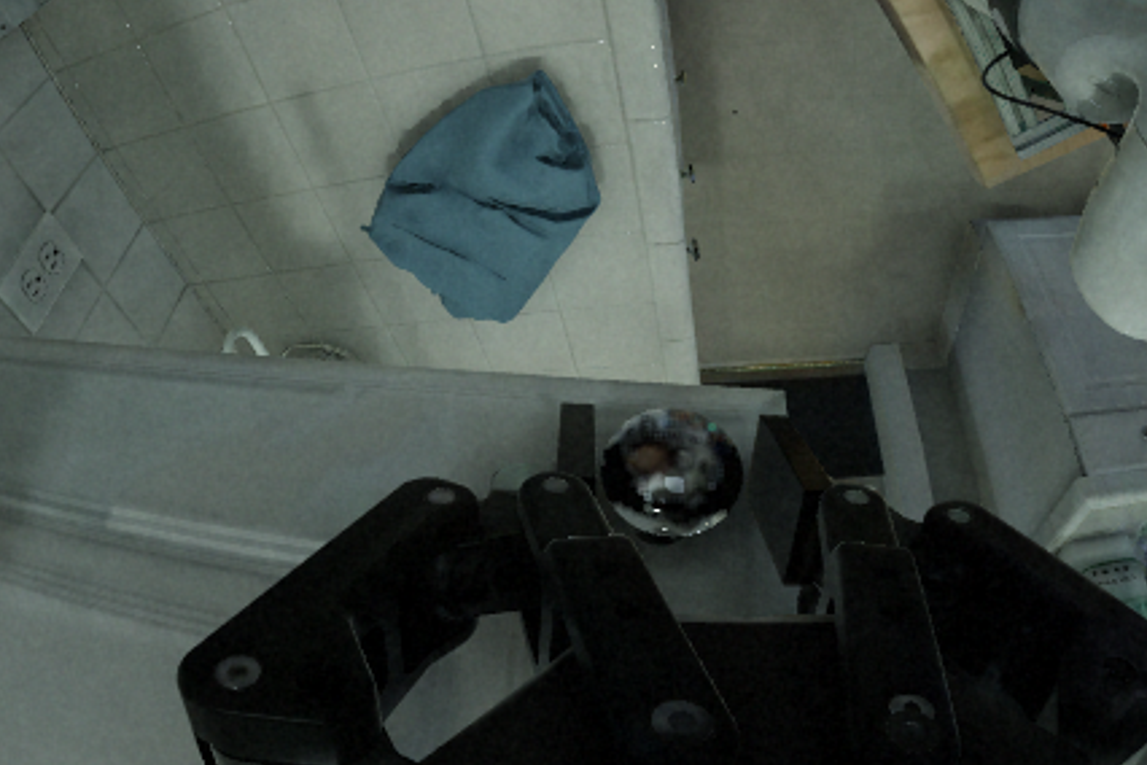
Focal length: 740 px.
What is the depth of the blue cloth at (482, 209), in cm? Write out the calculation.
Real size: about 21.2 cm
Edges: (420, 282), (568, 111)
Apparent size = sqrt((568 - 420)^2 + (282 - 111)^2) = 226 px
Depth = focal length * real size / apparent size = 740 * 21.2 / 226 = 69.4 cm
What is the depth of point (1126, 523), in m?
1.212
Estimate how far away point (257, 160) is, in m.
0.710
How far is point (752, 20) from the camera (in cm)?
144.6
